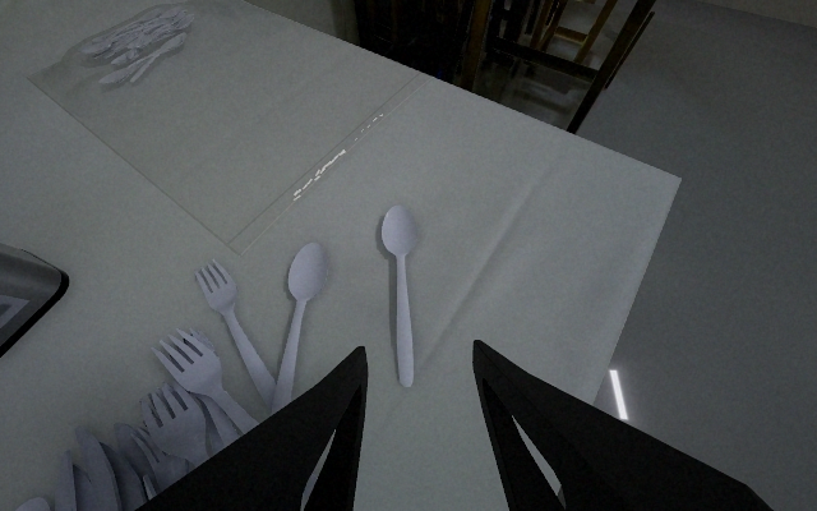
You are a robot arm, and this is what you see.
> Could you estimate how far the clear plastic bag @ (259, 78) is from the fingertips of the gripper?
16.1 inches
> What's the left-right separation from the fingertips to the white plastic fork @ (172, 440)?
Left 5.7 inches
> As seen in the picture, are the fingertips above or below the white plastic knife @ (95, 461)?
Above
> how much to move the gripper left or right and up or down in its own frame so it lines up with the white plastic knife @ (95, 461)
Left 8.1 inches, down 4.1 inches
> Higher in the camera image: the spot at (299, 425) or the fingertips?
The fingertips
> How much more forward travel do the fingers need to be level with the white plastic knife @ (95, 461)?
1.0 inches
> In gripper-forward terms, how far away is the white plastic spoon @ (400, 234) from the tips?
5.6 inches
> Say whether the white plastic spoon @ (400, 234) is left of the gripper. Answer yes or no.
Yes
